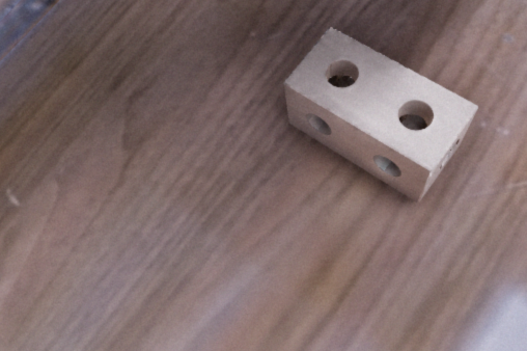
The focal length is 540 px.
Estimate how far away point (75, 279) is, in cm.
20.7
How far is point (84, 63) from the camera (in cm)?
24.4
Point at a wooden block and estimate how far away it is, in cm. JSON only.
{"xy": [375, 131], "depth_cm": 18.1}
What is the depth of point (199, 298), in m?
0.198
